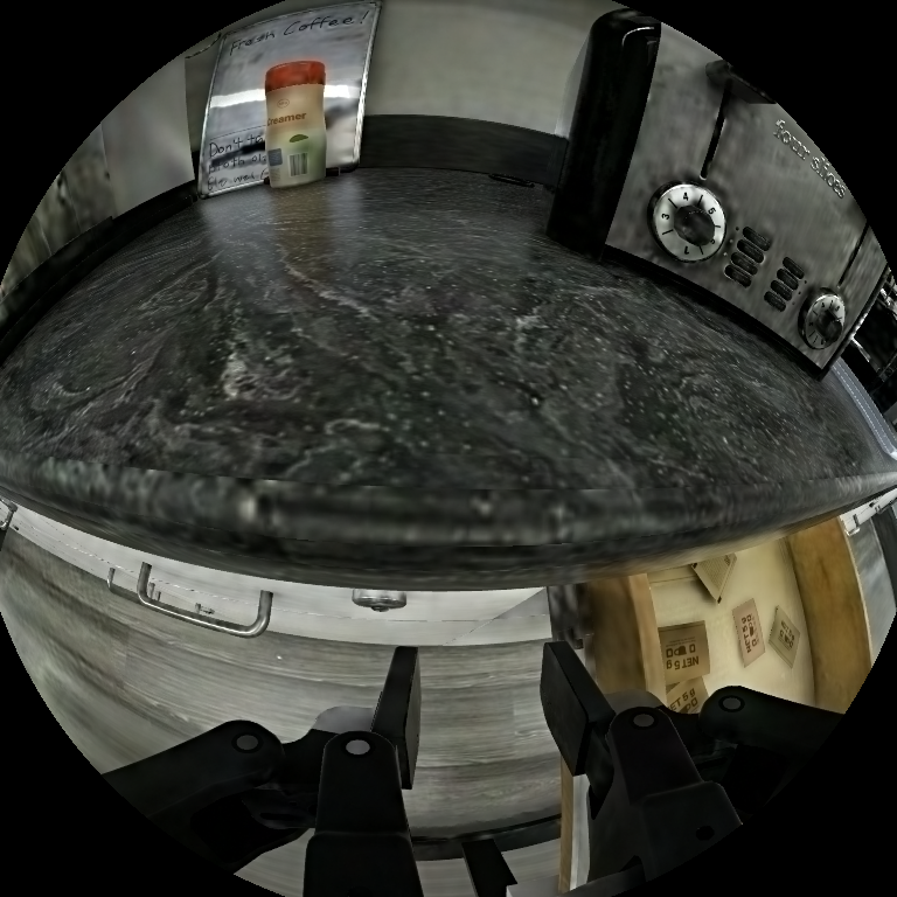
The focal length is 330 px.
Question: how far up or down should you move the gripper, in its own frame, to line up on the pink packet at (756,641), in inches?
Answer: down by 4 inches

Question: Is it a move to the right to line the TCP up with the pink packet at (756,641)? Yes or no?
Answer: yes

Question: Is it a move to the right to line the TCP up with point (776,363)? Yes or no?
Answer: yes

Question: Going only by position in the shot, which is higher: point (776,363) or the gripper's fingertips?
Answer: point (776,363)

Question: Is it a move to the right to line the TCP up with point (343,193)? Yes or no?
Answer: no

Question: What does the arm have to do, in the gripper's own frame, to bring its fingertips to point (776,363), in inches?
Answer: right by 8 inches / up by 5 inches / forward by 2 inches

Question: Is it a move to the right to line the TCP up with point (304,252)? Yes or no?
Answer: no

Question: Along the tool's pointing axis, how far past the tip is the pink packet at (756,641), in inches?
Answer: around 4 inches

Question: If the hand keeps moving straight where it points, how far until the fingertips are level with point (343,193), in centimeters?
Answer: around 13 centimeters

